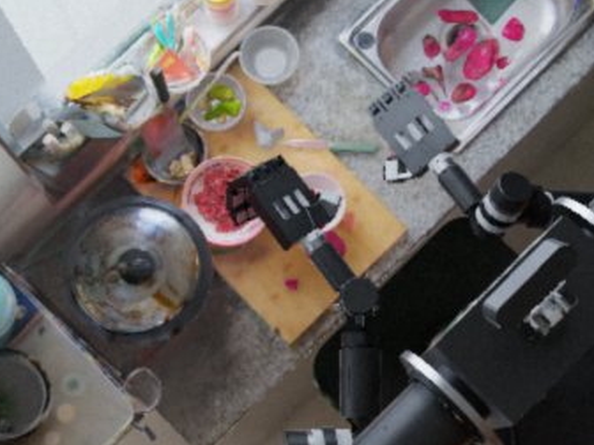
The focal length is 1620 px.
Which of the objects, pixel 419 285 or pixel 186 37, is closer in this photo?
pixel 186 37

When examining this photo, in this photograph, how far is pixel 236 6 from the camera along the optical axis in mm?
3185

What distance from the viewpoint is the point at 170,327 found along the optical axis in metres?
3.082

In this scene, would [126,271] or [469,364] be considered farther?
[126,271]

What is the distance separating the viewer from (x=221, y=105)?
3.281m

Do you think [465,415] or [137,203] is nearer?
[465,415]

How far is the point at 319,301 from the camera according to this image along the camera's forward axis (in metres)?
3.286

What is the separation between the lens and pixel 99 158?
10.444 feet

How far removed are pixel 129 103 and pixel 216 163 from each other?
217 mm

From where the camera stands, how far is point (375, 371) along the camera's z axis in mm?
2959

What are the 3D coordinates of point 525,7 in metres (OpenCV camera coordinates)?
(0.506, -0.475, 3.568)

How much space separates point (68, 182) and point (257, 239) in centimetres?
41.3

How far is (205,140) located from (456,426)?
1.017 m

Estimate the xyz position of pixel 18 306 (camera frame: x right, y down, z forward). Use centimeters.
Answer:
(-51.1, 15.4, 298.6)

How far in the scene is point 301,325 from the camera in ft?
10.757

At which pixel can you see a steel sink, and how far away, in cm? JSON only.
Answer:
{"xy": [561, 15], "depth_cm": 353.1}

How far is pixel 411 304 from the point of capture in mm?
3660

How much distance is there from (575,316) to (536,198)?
459mm
